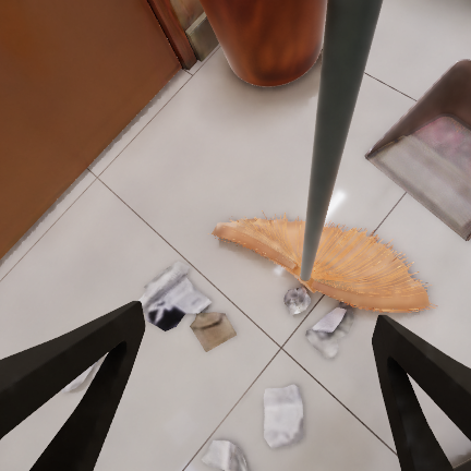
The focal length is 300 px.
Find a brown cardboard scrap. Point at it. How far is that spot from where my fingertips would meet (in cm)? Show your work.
Where the fingertips would meet: at (258, 321), depth: about 11.4 cm
Brown cardboard scrap: at (209, 335), depth: about 60.0 cm
Forward = object depth - fingertip depth = 60.0 - 11.4 = 48.6 cm
Right of the fingertips: about -11.0 cm
Down from the fingertips: about 17.0 cm
Distance = sqrt(forward^2 + right^2 + down^2) = sqrt(48.6^2 + (-11.0)^2 + 17.0^2) = 52.6 cm
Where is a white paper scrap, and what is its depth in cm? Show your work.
Location: (275, 427)
Opposite edges: (264, 417), (303, 417)
Apparent span = 303 - 264 = 39 px
Actual span: about 7.0 cm
Distance from the camera = focal length * actual span / apparent span = 300 * 7.0 / 39 = 53.8 cm
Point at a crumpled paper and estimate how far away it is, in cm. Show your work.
Location: (318, 333)
Opposite edges: (315, 348), (353, 316)
Apparent span = sqrt((353 - 315)^2 + (348 - 316)^2) = 50 px
Actual span: about 9.5 cm
Distance from the camera = focal length * actual span / apparent span = 300 * 9.5 / 50 = 57.0 cm
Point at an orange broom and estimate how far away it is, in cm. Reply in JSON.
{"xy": [334, 250], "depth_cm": 58.0}
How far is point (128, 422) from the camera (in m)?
0.584
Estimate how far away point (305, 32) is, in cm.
59.5
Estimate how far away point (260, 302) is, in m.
0.602
